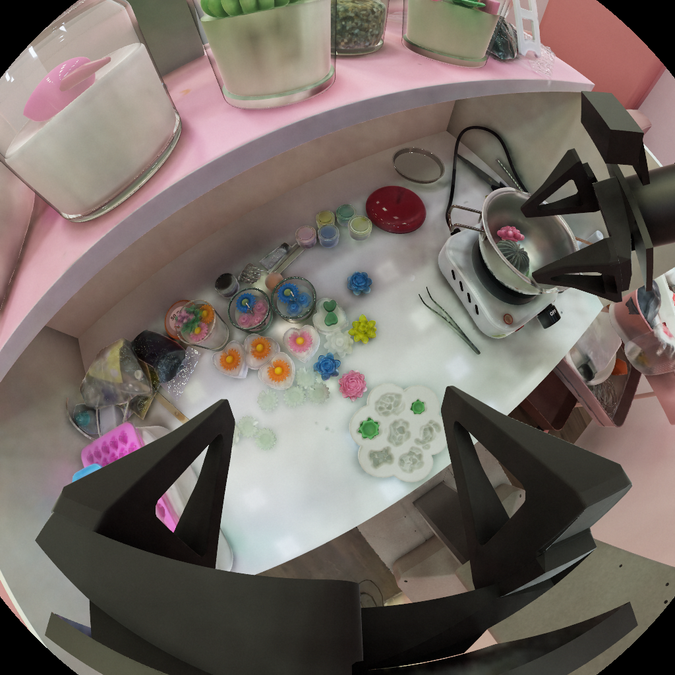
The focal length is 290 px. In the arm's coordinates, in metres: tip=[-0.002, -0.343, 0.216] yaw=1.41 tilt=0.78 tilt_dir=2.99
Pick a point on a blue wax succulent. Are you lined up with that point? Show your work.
Blue wax succulent: at (330, 366)
Where the gripper would land, going straight down: (341, 411)
Gap right in the image: about -0.012 m
Gap up in the image: about 0.054 m
Image right, in the arm's axes = (cos(yaw), sin(yaw)) = (cos(1.41), sin(1.41)) = (0.160, 0.987)
Image up, in the arm's axes = (-sin(yaw), cos(yaw)) = (-0.987, 0.160)
Move = gap right * image right + gap up * image up = -0.012 * (0.160, 0.987) + 0.054 * (-0.987, 0.160) = (-0.055, -0.003) m
New position = tip + move = (-0.002, -0.343) + (-0.055, -0.003) = (-0.057, -0.346) m
Distance to move = sqrt((-0.055)^2 + (-0.003)^2) = 0.055 m
Lined up (within 0.02 m)? 0.055 >= 0.02, so no
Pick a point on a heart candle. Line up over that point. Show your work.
Heart candle: at (283, 368)
Where the gripper would land, going straight down: (341, 411)
Gap right in the image: about -0.069 m
Gap up in the image: about 0.053 m
Image right, in the arm's axes = (cos(yaw), sin(yaw)) = (cos(1.41), sin(1.41)) = (0.160, 0.987)
Image up, in the arm's axes = (-sin(yaw), cos(yaw)) = (-0.987, 0.160)
Move = gap right * image right + gap up * image up = -0.069 * (0.160, 0.987) + 0.053 * (-0.987, 0.160) = (-0.063, -0.060) m
New position = tip + move = (-0.002, -0.343) + (-0.063, -0.060) = (-0.065, -0.403) m
Distance to move = sqrt((-0.063)^2 + (-0.060)^2) = 0.087 m
Already lined up (within 0.02 m)? 0.087 >= 0.02, so no
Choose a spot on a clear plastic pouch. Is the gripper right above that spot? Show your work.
Clear plastic pouch: at (102, 378)
Where the gripper would land, going straight down: (341, 411)
Gap right in the image: about -0.340 m
Gap up in the image: about 0.033 m
Image right, in the arm's axes = (cos(yaw), sin(yaw)) = (cos(1.41), sin(1.41)) = (0.160, 0.987)
Image up, in the arm's axes = (-sin(yaw), cos(yaw)) = (-0.987, 0.160)
Move = gap right * image right + gap up * image up = -0.340 * (0.160, 0.987) + 0.033 * (-0.987, 0.160) = (-0.087, -0.330) m
New position = tip + move = (-0.002, -0.343) + (-0.087, -0.330) = (-0.089, -0.673) m
Distance to move = sqrt((-0.087)^2 + (-0.330)^2) = 0.341 m
Lined up (within 0.02 m)? 0.341 >= 0.02, so no
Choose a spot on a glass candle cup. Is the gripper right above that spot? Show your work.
Glass candle cup: at (297, 294)
Where the gripper would land, going straight down: (341, 411)
Gap right in the image: about -0.050 m
Gap up in the image: about 0.143 m
Image right, in the arm's axes = (cos(yaw), sin(yaw)) = (cos(1.41), sin(1.41)) = (0.160, 0.987)
Image up, in the arm's axes = (-sin(yaw), cos(yaw)) = (-0.987, 0.160)
Move = gap right * image right + gap up * image up = -0.050 * (0.160, 0.987) + 0.143 * (-0.987, 0.160) = (-0.149, -0.026) m
New position = tip + move = (-0.002, -0.343) + (-0.149, -0.026) = (-0.151, -0.369) m
Distance to move = sqrt((-0.149)^2 + (-0.026)^2) = 0.151 m
Lined up (within 0.02 m)? 0.151 >= 0.02, so no
